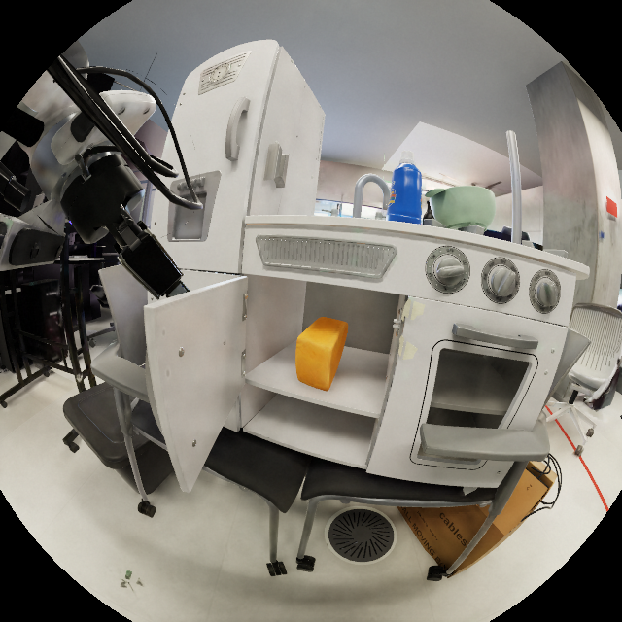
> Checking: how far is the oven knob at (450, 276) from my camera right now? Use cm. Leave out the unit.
25.5
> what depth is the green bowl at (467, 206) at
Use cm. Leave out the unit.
28.7
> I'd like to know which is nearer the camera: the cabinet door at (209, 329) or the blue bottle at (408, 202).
cabinet door
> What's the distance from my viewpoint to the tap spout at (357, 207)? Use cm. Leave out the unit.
49.6
